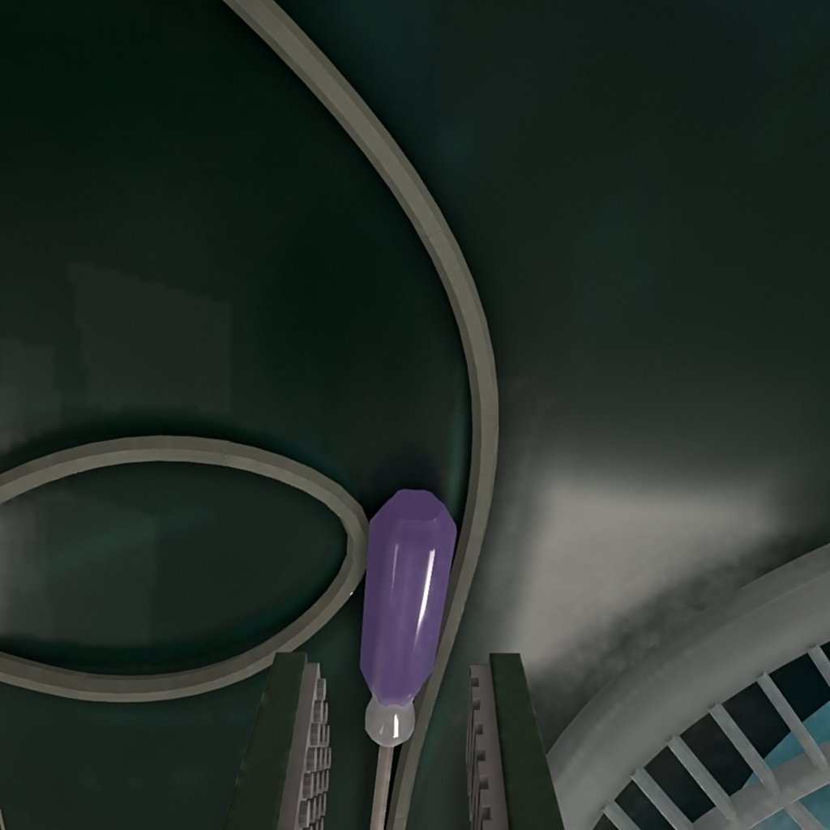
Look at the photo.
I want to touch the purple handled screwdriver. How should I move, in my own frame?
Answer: left: 1 millimeter, then up: 5 millimeters, then forward: 26 millimeters
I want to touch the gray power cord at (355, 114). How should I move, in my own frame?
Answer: left: 6 millimeters, then up: 85 millimeters, then forward: 37 millimeters
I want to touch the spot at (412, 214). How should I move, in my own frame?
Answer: right: 2 millimeters, then up: 70 millimeters, then forward: 37 millimeters
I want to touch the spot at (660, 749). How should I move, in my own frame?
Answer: right: 49 millimeters, then down: 25 millimeters, then forward: 15 millimeters
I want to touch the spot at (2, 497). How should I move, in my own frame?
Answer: left: 70 millimeters, then up: 23 millimeters, then forward: 29 millimeters
